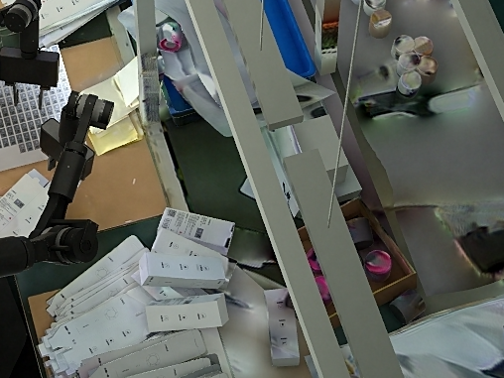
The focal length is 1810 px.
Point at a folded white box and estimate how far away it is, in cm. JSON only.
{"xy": [205, 311], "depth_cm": 407.6}
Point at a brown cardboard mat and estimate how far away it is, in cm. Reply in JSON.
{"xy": [43, 317], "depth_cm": 425.3}
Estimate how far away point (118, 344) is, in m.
4.156
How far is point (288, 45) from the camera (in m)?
4.537
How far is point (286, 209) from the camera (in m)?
2.938
